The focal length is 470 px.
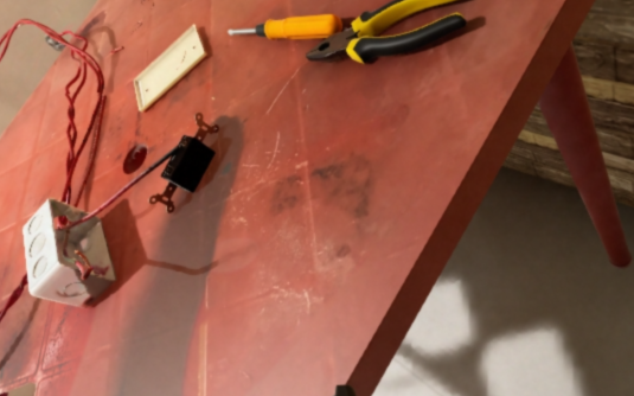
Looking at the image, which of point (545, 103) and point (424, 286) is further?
point (545, 103)

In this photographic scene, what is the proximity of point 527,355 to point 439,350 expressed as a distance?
0.625ft

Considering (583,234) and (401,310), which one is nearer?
(401,310)

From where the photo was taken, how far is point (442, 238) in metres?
0.336

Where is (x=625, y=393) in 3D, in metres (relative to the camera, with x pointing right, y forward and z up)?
(0.561, 0.790, -0.354)

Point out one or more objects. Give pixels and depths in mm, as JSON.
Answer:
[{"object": "cream cover plate", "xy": [152, 78], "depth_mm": 647}, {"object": "red twisted wire", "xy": [58, 45], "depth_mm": 899}, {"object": "screwdriver", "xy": [271, 27], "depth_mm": 512}]

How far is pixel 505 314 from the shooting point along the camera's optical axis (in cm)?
96.7

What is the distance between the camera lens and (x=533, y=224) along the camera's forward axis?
101.4 cm

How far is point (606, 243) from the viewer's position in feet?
2.597

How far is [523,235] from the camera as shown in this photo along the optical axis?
3.338 feet

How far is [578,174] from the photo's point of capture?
1.980ft

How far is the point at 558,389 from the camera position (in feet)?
2.796

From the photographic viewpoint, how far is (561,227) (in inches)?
38.50

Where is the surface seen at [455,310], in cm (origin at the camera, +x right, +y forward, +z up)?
(31.7, 103.3, -25.5)

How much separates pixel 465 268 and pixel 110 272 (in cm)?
78.8

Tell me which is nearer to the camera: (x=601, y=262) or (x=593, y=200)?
(x=593, y=200)

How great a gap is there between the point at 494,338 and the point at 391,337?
28.83 inches

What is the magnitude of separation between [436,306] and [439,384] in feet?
0.567
